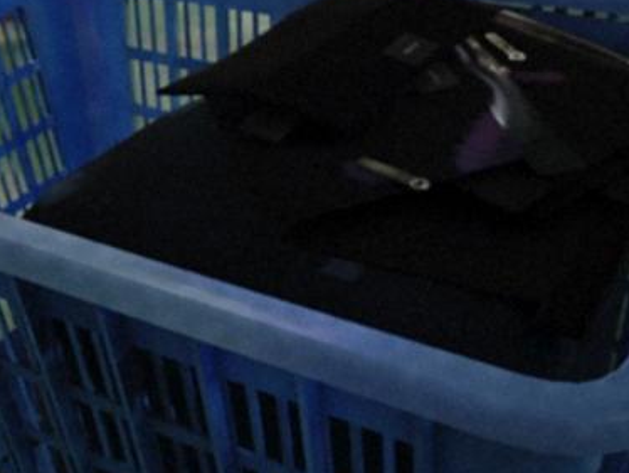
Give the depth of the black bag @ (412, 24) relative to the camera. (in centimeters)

69.8

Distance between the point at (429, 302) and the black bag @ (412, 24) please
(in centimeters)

24.3

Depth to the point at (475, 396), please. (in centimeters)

39.2

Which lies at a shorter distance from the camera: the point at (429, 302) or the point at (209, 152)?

point at (429, 302)

